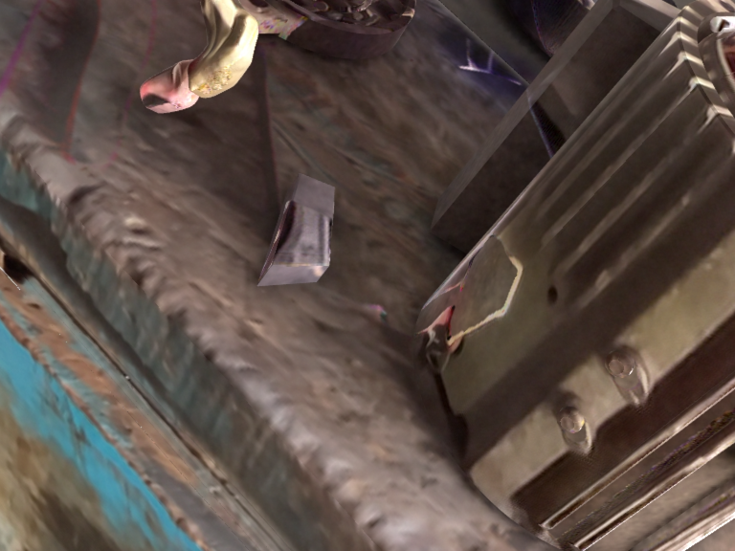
The small grey metal wedge at (x=282, y=264) has a depth from the camera of 0.32 m.
Of pixel (x=653, y=414) and pixel (x=475, y=248), the one with the larger depth is pixel (x=475, y=248).
The estimated depth of pixel (x=623, y=314) from the camera is 0.27 m.
Pixel (x=526, y=183) is at a depth of 0.36 m.
Pixel (x=501, y=185) has a depth from the camera of 0.36 m.
In camera coordinates, pixel (x=716, y=427) has a depth of 0.27 m.
Relative to the camera, pixel (x=615, y=135) sits at a depth of 0.27 m.
